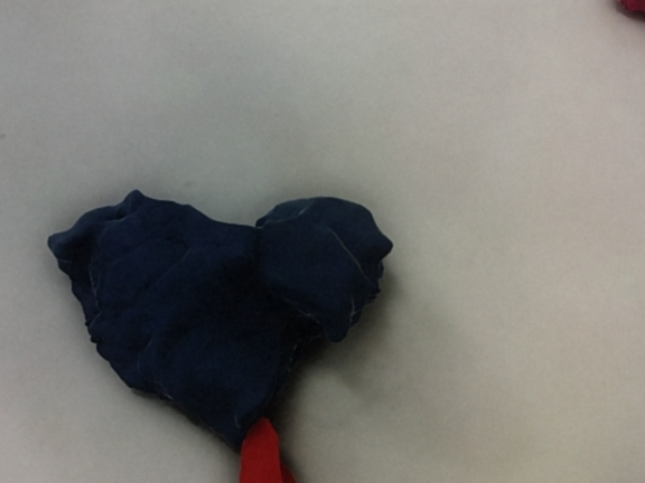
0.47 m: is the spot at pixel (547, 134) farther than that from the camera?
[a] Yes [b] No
b

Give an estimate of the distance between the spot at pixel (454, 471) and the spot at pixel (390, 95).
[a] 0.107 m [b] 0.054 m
a

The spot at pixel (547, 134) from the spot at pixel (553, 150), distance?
0.006 m

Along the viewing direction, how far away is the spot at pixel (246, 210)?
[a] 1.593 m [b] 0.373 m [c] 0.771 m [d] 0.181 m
d

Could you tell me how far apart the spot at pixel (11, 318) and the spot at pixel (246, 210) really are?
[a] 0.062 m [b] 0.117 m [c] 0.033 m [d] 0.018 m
a

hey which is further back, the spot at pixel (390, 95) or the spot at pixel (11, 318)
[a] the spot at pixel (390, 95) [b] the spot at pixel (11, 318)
a

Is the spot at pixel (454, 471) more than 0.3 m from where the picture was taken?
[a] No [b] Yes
a

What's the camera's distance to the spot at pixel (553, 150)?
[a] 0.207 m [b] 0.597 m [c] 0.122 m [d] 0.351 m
a

